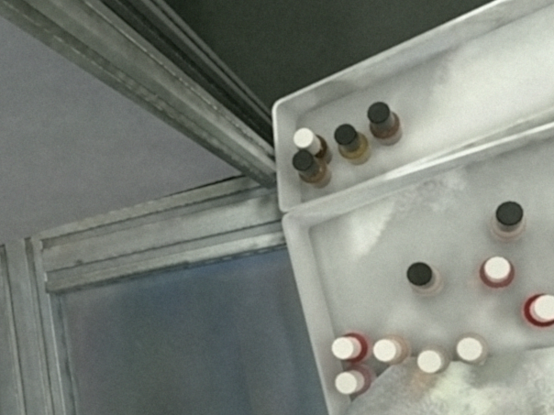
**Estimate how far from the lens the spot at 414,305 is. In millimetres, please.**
514 millimetres

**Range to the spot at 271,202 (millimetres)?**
559 millimetres

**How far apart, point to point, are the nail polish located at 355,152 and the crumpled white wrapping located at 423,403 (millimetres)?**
177 millimetres

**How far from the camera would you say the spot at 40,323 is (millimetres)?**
610 millimetres

